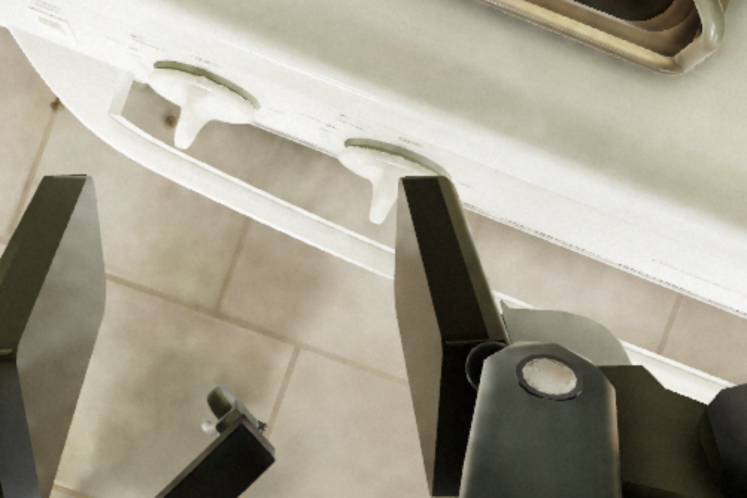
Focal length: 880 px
Find the distance between the burner knob seen at (216, 97) and the camera. I need it in metres. Leave out the unit. 0.367
For alignment with the burner knob seen at (216, 97), is a rightward move of the end effector required? No.
Estimate how much forward motion is left before the fingertips draw level with the oven door seen at (93, 91). I need it in metres. Leave out the unit. 0.304
Test item: indicate whether the oven door seen at (93, 91) is located left or right of the gripper. left
Is the spot at (540, 38) located at the right of the gripper, in this picture? Yes.
Checking: how far is the spot at (191, 42) from my camera right now (metres)? Leave out the unit. 0.330
Distance the end effector must still advance to draw even with the spot at (540, 38) (metres)? Leave out the unit. 0.204
